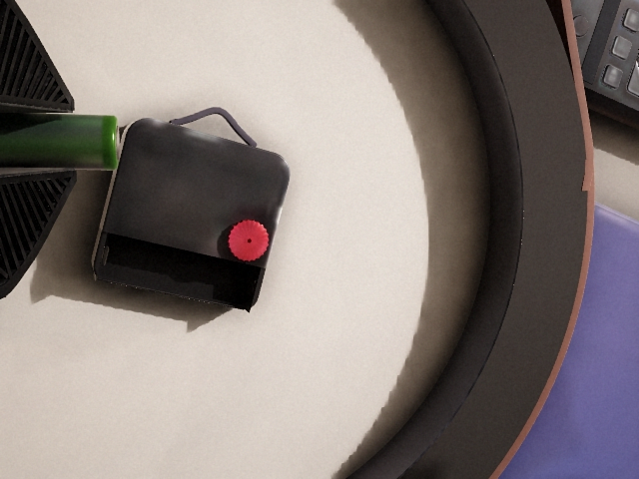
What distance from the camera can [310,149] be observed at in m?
0.285

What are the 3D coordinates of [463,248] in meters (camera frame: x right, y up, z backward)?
(0.058, -0.004, -0.311)

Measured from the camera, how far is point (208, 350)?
0.281m

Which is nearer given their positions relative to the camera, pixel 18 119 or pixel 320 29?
pixel 18 119

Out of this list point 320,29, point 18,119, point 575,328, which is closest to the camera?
point 18,119

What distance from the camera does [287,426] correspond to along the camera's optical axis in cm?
29.4

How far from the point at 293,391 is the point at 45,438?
0.090 m

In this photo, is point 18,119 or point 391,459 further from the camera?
point 391,459

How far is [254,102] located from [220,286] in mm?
67

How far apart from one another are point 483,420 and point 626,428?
0.095 metres

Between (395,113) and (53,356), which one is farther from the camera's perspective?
(395,113)

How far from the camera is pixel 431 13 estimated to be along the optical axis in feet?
0.967

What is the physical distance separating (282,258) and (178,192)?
5.1 cm

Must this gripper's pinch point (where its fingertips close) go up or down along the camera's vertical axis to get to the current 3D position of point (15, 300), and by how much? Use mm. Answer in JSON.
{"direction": "down", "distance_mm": 45}

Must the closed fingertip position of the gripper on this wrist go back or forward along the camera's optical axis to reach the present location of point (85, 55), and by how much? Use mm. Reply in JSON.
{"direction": "forward", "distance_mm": 65}

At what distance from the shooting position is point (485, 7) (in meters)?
0.276

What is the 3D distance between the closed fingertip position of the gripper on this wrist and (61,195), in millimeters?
20

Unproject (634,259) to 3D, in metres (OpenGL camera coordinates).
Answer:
(0.139, -0.009, -0.340)

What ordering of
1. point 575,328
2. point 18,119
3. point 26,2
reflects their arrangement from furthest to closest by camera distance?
point 575,328 > point 26,2 > point 18,119

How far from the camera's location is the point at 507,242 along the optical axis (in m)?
0.300

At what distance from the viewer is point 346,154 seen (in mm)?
290

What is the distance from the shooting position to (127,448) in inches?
10.84

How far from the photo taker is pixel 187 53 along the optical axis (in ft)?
0.875

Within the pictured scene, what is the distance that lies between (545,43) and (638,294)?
127mm

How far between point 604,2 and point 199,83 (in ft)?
0.559

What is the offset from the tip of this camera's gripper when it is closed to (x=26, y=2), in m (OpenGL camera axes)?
(-0.021, 0.052, -0.058)

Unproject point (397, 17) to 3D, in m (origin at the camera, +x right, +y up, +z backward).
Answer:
(0.030, 0.084, -0.290)
